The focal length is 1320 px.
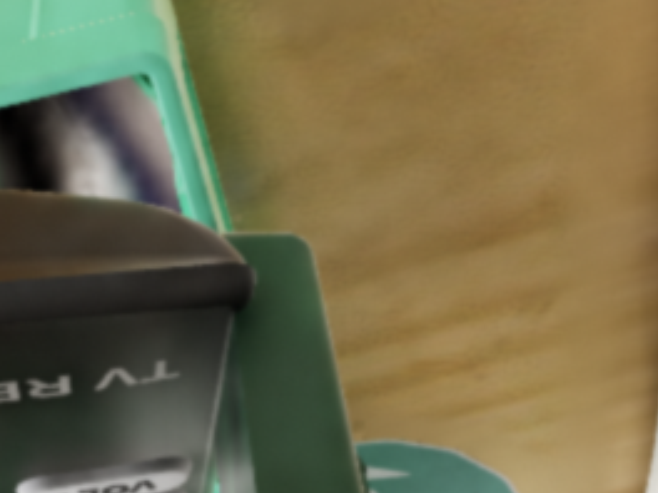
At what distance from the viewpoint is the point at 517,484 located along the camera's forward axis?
244mm

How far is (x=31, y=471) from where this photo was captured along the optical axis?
0.335 feet

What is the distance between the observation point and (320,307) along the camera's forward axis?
87mm

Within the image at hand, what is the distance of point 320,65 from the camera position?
0.617 feet

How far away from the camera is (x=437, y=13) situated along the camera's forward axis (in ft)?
0.610

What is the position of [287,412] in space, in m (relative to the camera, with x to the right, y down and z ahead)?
(-0.002, 0.010, 0.078)

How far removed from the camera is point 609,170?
206 millimetres

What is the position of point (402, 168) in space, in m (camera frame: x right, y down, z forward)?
(0.011, -0.012, 0.200)

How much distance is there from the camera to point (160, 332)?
0.084 m

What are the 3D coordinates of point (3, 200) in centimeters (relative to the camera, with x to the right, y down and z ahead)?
(-2.2, -0.3, 8.9)

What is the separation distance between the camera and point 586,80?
0.196 metres

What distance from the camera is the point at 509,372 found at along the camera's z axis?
0.227m

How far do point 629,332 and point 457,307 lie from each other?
29 millimetres
